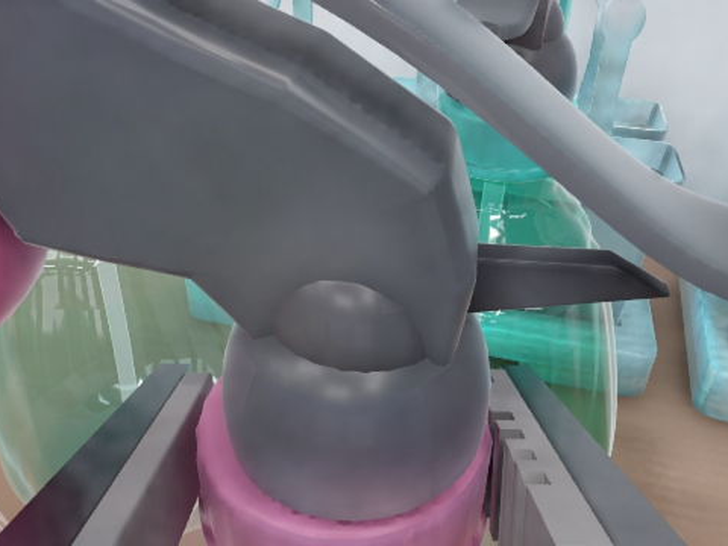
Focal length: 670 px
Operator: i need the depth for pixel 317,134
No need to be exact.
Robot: Roughly 5 cm from the viewpoint.
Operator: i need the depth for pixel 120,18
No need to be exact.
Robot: Roughly 4 cm from the viewpoint.
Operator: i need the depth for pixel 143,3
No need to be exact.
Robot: Roughly 4 cm from the viewpoint.
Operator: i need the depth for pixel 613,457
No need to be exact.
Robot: Roughly 24 cm from the viewpoint.
